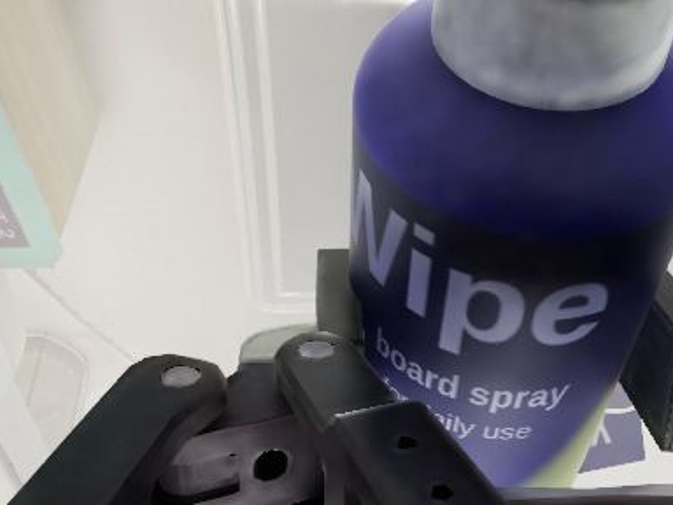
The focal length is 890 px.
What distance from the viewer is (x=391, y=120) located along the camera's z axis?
4.51 inches

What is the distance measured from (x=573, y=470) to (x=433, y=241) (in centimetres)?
7.5

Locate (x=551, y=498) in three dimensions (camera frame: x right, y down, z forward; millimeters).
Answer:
(24, 28, 100)

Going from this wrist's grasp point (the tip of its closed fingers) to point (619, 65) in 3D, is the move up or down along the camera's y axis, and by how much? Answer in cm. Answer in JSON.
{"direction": "up", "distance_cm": 2.8}

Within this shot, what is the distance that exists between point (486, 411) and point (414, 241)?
3.6 cm

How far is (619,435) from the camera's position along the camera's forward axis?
26.2 centimetres

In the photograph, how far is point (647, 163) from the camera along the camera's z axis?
0.354ft

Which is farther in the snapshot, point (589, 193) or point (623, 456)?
point (623, 456)

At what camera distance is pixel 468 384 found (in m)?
0.135

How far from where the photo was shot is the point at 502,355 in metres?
0.128

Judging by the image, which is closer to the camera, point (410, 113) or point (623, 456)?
point (410, 113)

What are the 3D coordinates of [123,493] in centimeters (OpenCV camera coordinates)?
(-2.3, 2.6, 9.6)

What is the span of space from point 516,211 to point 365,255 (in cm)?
3.2

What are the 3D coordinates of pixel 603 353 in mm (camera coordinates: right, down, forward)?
(40, 15, 133)

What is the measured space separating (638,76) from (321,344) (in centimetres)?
5.4

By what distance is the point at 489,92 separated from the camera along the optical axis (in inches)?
4.27

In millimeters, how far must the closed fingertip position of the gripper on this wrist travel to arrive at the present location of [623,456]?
115

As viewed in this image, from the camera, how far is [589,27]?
0.323 feet

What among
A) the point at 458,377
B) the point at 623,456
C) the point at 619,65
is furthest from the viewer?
the point at 623,456

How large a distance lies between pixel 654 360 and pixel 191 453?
0.250 feet

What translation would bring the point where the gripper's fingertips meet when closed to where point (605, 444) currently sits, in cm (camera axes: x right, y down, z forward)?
(5.2, 5.0, 8.8)

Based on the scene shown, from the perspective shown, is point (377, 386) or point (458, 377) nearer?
point (377, 386)

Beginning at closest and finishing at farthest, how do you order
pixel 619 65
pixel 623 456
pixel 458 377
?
pixel 619 65
pixel 458 377
pixel 623 456

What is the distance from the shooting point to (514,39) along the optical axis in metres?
0.102

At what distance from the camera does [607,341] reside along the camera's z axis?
0.130 m

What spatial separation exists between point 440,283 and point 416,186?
1.6 cm

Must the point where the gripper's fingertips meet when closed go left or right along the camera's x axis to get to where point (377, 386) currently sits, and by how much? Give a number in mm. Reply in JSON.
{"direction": "left", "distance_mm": 22}
